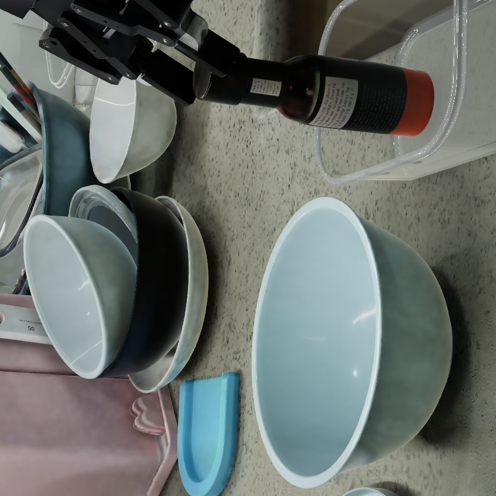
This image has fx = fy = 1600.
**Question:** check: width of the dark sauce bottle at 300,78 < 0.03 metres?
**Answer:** nope

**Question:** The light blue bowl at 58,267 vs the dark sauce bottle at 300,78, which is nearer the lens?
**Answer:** the dark sauce bottle

